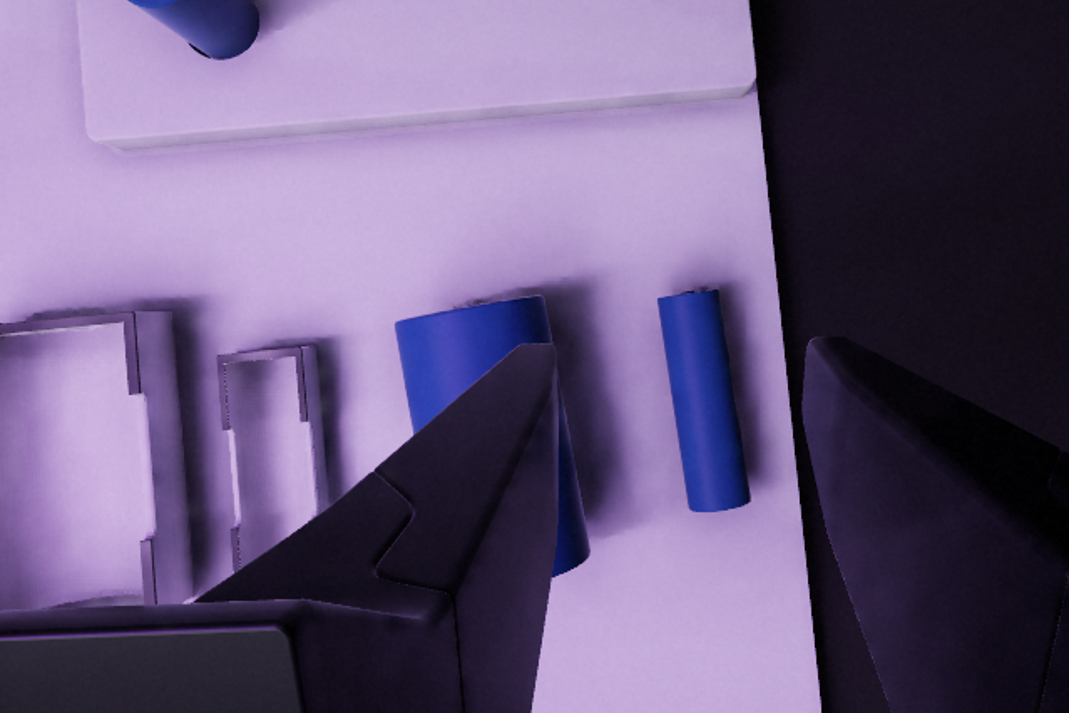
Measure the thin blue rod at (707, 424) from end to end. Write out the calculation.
Actual size ≈ 5.0 cm
Opposite edges: (687, 291), (720, 511)
Size in the image = √((720 − 687)² + (511 − 291)²) = 222 px
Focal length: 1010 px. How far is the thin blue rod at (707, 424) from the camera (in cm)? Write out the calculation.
Distance = focal length × actual size ÷ size in the image = 1010 × 5.0 ÷ 222 = 22.7 cm
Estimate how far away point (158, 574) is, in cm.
21.3
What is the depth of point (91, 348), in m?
0.231
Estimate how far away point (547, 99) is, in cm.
22.7
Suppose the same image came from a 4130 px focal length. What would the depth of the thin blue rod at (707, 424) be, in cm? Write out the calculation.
Distance = focal length × actual size ÷ size in the image = 4130 × 5.0 ÷ 222 = 93.0 cm
